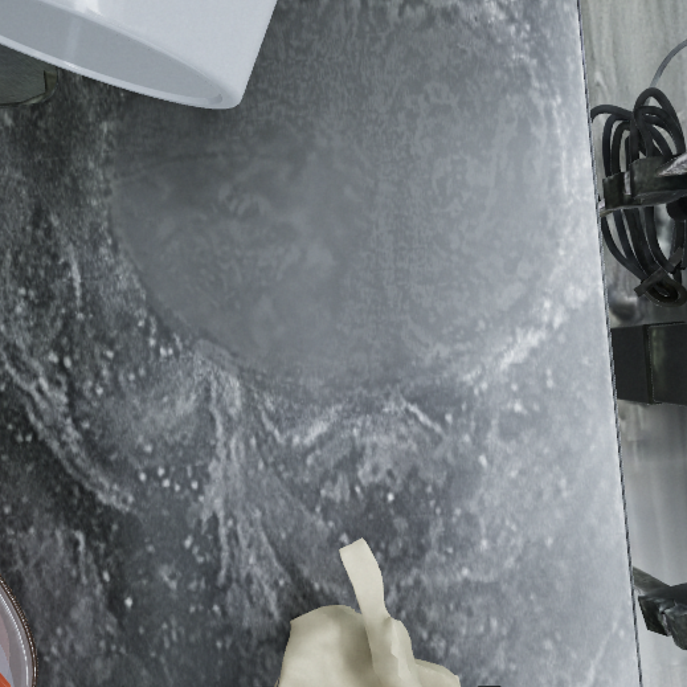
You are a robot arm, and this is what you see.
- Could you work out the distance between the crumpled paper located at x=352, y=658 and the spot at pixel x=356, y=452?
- approximately 2.5 inches
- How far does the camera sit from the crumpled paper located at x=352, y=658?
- approximately 7.1 inches
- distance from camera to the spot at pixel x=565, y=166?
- approximately 8.7 inches
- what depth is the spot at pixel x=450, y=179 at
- approximately 8.7 inches
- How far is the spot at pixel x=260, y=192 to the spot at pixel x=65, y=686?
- approximately 7.1 inches
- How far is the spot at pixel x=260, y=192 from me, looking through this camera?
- approximately 8.8 inches
